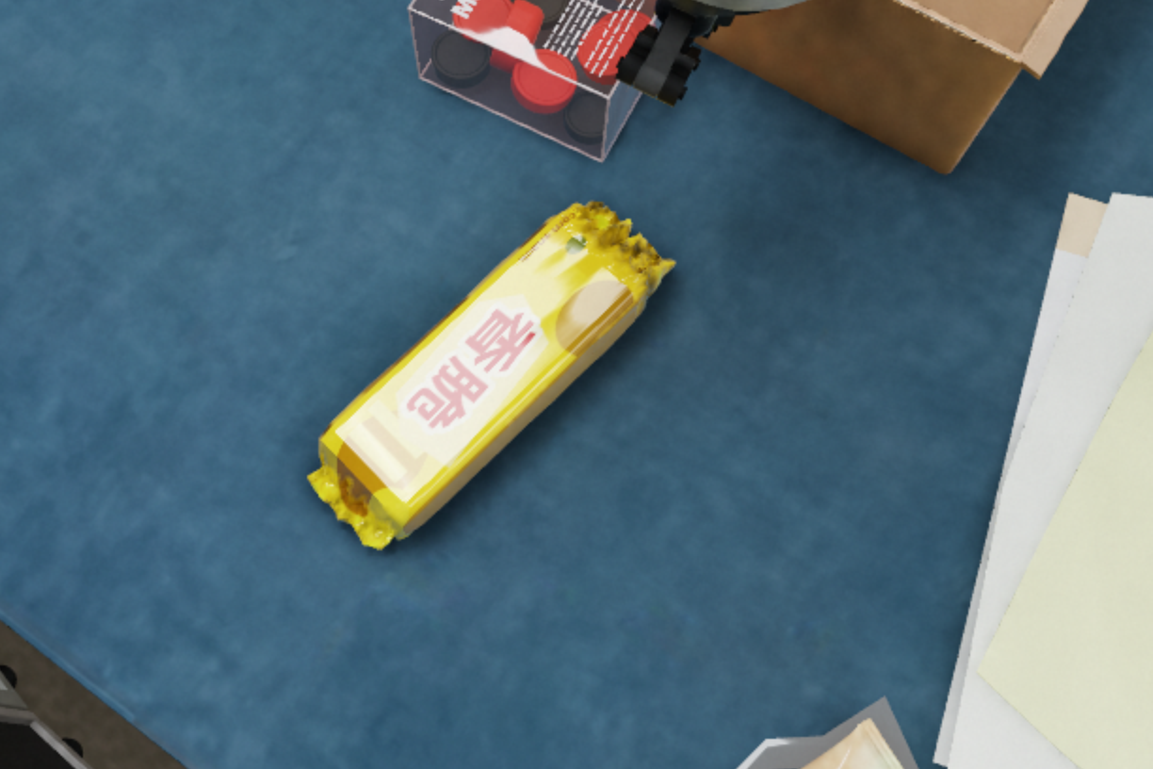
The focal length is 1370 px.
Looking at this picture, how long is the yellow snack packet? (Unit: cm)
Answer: 19.9 cm
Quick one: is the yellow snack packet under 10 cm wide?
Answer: yes
